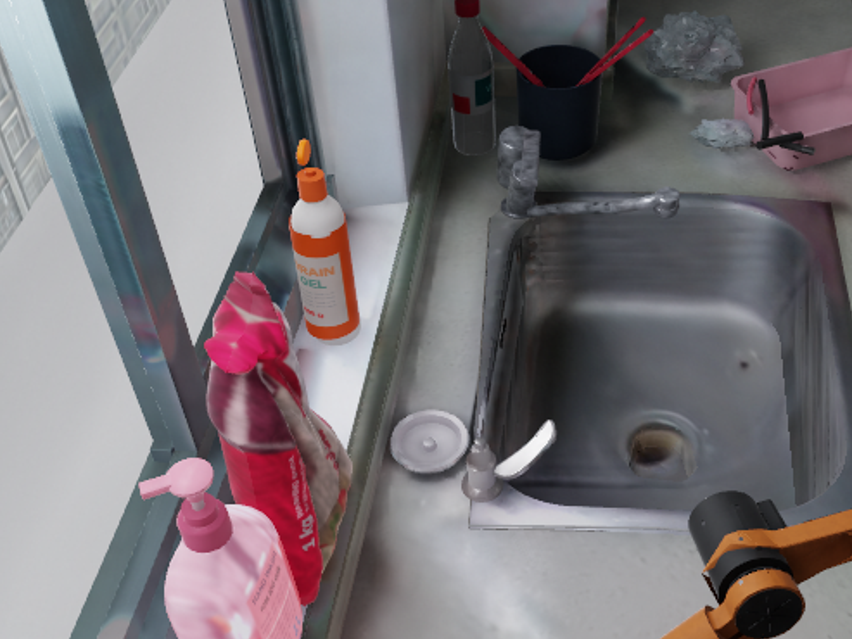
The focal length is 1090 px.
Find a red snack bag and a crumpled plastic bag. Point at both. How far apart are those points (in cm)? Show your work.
Red snack bag: pixel (305, 456), depth ≈ 94.9 cm
Crumpled plastic bag: pixel (707, 54), depth ≈ 160.0 cm
Offset in the image plane ≈ 70.7 cm
Depth offset = 160.0 − 94.9 = 65.1 cm
Straight-line distance = √(offset in the image plane² + depth offset²) = √(70.7² + 65.1²) = 96.1 cm
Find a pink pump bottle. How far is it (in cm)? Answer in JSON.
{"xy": [249, 610], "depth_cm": 83.3}
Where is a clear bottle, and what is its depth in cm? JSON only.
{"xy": [477, 95], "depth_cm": 148.8}
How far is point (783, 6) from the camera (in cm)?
183.9
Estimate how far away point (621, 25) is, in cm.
181.3
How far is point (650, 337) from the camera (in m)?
1.500
